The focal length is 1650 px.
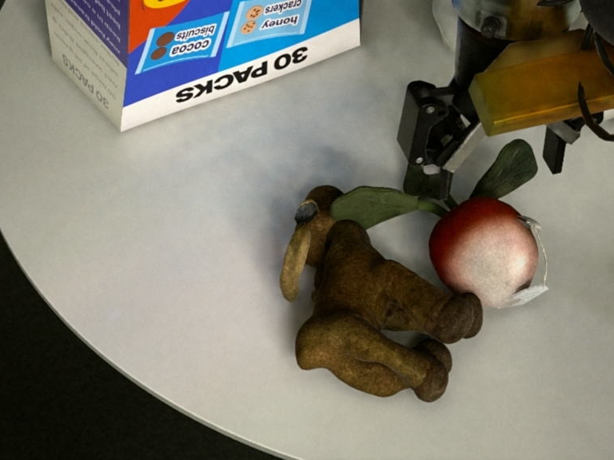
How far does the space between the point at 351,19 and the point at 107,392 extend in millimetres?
1239

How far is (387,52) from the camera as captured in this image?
1526 millimetres

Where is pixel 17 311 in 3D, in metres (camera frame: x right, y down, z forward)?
(-0.475, 0.134, 2.717)

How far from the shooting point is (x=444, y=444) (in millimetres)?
1223

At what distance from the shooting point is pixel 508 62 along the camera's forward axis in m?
1.070

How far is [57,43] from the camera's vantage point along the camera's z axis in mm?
1483

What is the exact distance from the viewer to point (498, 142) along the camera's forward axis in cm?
144.6

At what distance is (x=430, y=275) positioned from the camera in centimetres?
133.8

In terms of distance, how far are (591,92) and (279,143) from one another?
430 mm

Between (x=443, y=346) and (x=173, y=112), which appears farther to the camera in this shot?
(x=173, y=112)

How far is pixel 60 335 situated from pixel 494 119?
1.732m

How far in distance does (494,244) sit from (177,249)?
0.264m

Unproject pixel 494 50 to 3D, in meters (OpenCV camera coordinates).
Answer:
(0.126, -0.120, 1.110)

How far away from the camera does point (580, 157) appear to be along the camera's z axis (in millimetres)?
1435

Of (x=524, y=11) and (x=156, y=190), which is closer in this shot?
(x=524, y=11)

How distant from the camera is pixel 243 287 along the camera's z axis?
1.326m

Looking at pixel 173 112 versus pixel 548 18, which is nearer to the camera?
pixel 548 18
